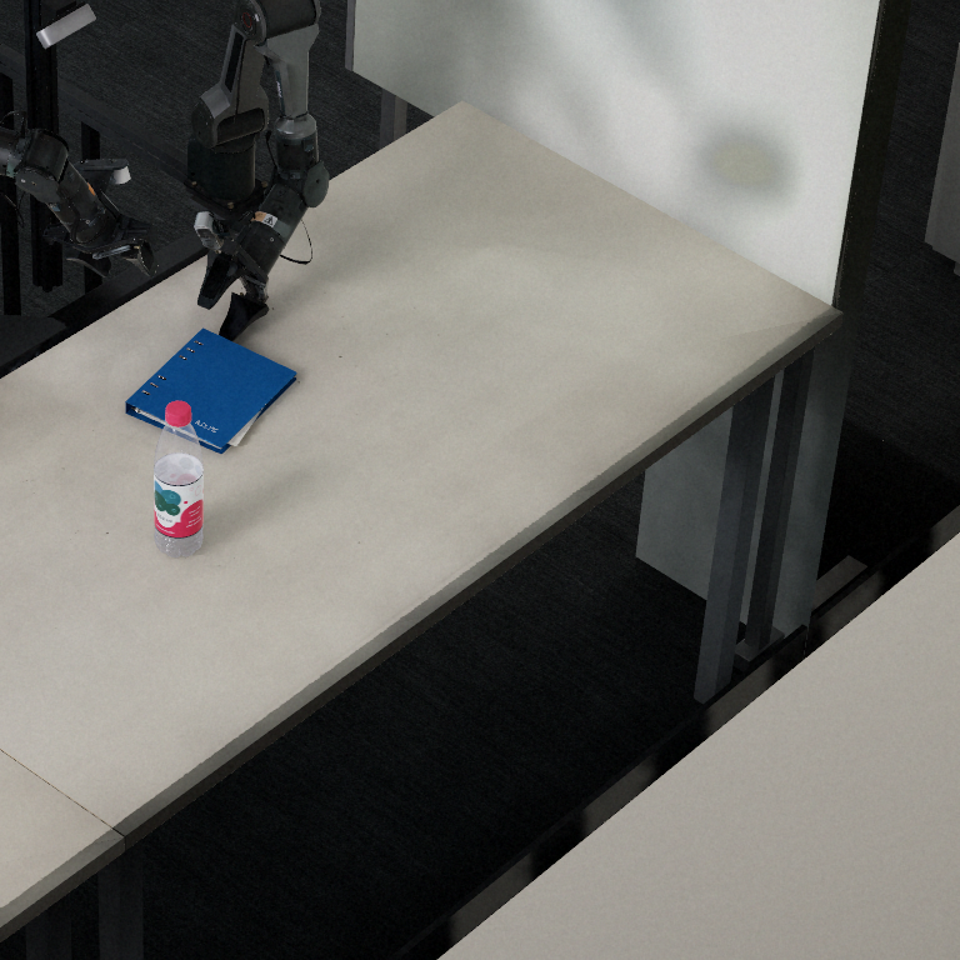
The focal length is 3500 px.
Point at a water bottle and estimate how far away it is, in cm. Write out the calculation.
Location: (175, 538)
Edges: (153, 489), (203, 489)
Span in pixels = 203 - 153 = 50 px
Real span ~ 6.2 cm
Distance from the camera = focal length * real span / span in pixels = 3500 * 6.2 / 50 = 434.0 cm
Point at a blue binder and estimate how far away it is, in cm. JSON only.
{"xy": [241, 385], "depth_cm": 470.2}
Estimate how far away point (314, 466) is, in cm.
460.9
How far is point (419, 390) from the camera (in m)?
4.74
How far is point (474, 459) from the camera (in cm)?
463.9
